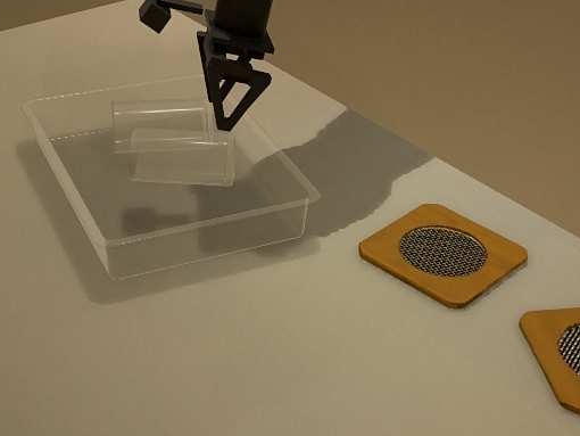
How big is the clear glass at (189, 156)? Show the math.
Physical size ~ 12.1 cm
Opposite edges: (128, 153), (235, 159)
Size in pixels = sqrt((235 - 128)**2 + (159 - 153)**2) = 107 px
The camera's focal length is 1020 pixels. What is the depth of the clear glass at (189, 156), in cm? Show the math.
Depth = focal length * physical size / size in pixels = 1020 * 12.1 / 107 = 115.3 cm
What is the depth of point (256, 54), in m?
1.087
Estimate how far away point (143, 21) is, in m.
1.035
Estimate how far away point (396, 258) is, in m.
1.102
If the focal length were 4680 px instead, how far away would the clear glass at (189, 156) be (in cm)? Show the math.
Depth = focal length * physical size / size in pixels = 4680 * 12.1 / 107 = 529.2 cm
